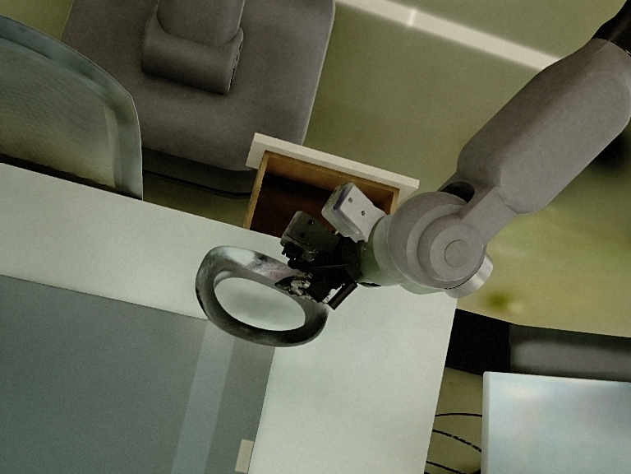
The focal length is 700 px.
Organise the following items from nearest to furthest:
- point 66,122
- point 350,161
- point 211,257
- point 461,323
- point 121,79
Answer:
point 211,257 → point 66,122 → point 350,161 → point 461,323 → point 121,79

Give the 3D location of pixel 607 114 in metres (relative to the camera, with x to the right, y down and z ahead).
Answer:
(0.270, -0.113, 0.644)

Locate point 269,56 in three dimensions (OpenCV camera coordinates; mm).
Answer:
(-102, -403, 1555)

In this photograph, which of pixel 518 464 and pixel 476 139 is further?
pixel 518 464

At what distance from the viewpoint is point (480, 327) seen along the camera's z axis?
1366 mm

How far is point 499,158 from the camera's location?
641 mm

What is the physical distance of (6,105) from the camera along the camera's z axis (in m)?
0.924

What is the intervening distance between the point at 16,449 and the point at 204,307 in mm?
316

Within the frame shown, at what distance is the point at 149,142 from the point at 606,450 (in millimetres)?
1053

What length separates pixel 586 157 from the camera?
2.135 feet

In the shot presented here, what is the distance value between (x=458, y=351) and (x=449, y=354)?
18 mm

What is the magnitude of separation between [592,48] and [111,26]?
1.129m

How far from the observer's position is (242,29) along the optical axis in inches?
61.23

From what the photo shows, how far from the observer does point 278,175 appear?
1.384 m

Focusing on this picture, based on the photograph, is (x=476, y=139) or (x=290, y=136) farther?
(x=290, y=136)

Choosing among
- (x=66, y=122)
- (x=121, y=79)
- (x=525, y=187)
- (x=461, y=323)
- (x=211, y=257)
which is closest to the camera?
(x=525, y=187)

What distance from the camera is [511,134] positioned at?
65.0 centimetres

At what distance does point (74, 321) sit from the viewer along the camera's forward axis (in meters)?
0.945

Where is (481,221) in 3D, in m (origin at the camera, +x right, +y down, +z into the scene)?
(0.154, -0.014, 0.645)

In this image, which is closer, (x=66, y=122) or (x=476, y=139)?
(x=476, y=139)

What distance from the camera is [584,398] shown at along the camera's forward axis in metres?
0.929

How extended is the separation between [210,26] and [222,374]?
77.0 cm

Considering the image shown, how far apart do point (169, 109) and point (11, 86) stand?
23.86 inches
